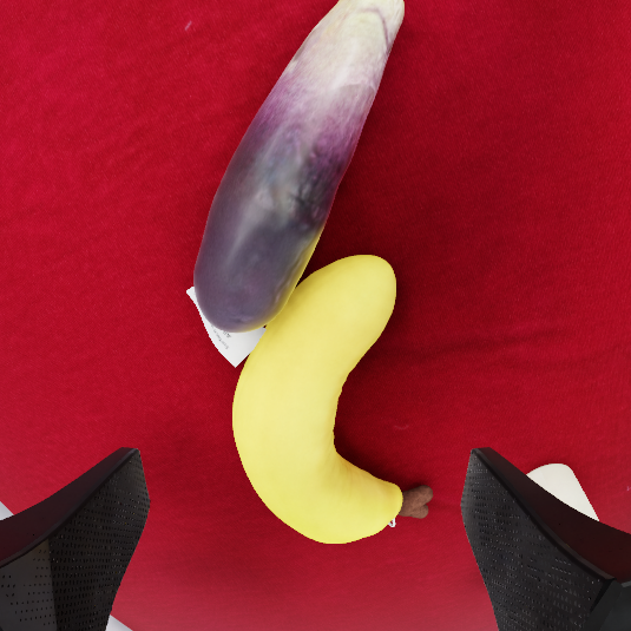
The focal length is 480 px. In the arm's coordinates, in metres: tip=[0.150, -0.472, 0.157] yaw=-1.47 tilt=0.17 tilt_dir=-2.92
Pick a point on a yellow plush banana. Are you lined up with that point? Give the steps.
Yellow plush banana: pixel (289, 465)
Spot straight below the gripper: (304, 347)
Gap right in the picture ≈ -0.007 m
Gap up in the picture ≈ -0.062 m
Picture right, in the arm's axes = (cos(yaw), sin(yaw)) = (cos(-1.47), sin(-1.47)) = (0.101, -0.995)
Picture up, in the arm's axes = (-sin(yaw), cos(yaw)) = (0.995, 0.101)
Move = gap right * picture right + gap up * picture up = -0.007 * (0.101, -0.995) + (-0.062) * (0.995, 0.101) = (-0.062, 0.001) m
New position = tip + move = (0.150, -0.472) + (-0.062, 0.001) = (0.088, -0.471) m
Distance to move = sqrt((-0.062)^2 + 0.001^2) = 0.062 m
Lined up (within 0.02 m)? 0.062 >= 0.02, so no
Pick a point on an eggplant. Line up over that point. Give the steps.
Eggplant: pixel (304, 164)
Spot straight below the gripper: (304, 347)
Gap right in the picture ≈ 0.001 m
Gap up in the picture ≈ 0.073 m
Picture right, in the arm's axes = (cos(yaw), sin(yaw)) = (cos(-1.47), sin(-1.47)) = (0.101, -0.995)
Picture up, in the arm's axes = (-sin(yaw), cos(yaw)) = (0.995, 0.101)
Move = gap right * picture right + gap up * picture up = 0.001 * (0.101, -0.995) + 0.073 * (0.995, 0.101) = (0.073, 0.006) m
New position = tip + move = (0.150, -0.472) + (0.073, 0.006) = (0.223, -0.466) m
Distance to move = sqrt(0.073^2 + 0.006^2) = 0.073 m
Lined up before the move (within 0.02 m)? 0.073 >= 0.02, so no
